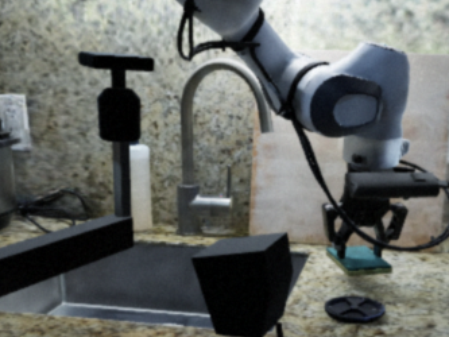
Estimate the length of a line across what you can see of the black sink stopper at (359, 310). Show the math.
Real size ≈ 8.9 cm
Opposite edges: (324, 310), (385, 310)
Apparent size = 385 − 324 = 61 px
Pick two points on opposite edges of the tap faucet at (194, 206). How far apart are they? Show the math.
Real size ≈ 10.5 cm
Opposite edges: (194, 185), (194, 235)
Apparent size = 235 − 185 = 50 px
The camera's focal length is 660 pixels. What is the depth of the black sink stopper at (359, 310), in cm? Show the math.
Depth = focal length × real size / apparent size = 660 × 8.9 / 61 = 96.3 cm
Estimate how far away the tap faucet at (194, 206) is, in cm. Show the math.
Depth = focal length × real size / apparent size = 660 × 10.5 / 50 = 138.6 cm
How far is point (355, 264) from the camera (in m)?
1.061
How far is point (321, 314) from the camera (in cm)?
98.3
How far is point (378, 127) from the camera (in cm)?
97.1
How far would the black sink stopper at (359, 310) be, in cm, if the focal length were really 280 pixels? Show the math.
Depth = focal length × real size / apparent size = 280 × 8.9 / 61 = 40.9 cm
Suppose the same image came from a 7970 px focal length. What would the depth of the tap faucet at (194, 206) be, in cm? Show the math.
Depth = focal length × real size / apparent size = 7970 × 10.5 / 50 = 1673.7 cm
